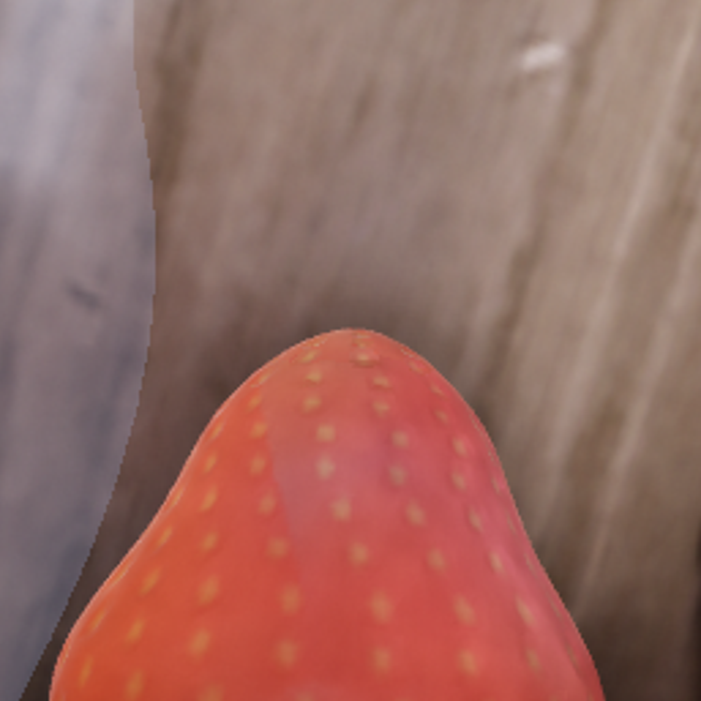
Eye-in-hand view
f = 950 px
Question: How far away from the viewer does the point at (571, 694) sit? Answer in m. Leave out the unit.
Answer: 0.070

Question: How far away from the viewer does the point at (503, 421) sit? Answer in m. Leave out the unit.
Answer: 0.098

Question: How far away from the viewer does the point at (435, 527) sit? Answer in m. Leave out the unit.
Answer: 0.071

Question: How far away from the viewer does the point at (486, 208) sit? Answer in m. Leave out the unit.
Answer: 0.091

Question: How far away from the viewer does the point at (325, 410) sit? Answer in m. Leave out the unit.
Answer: 0.074

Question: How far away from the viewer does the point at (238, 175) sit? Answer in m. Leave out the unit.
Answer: 0.089

